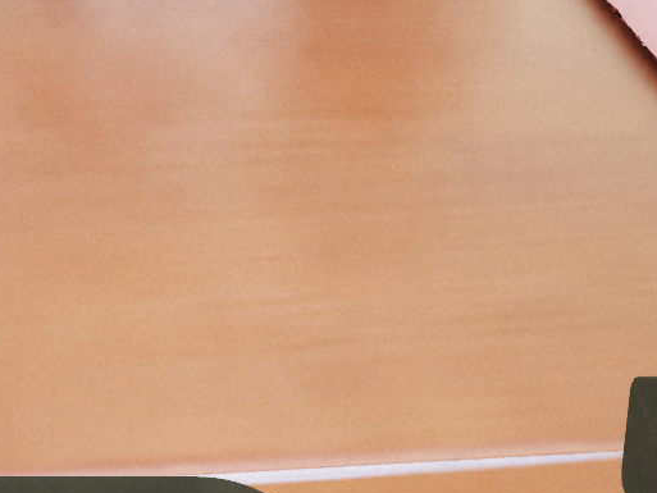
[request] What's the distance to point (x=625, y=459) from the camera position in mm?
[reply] 128 millimetres.
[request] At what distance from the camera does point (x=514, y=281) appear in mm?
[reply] 259 millimetres.
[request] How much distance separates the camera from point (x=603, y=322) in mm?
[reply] 247 millimetres.
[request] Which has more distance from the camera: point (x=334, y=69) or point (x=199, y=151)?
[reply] Point (x=334, y=69).
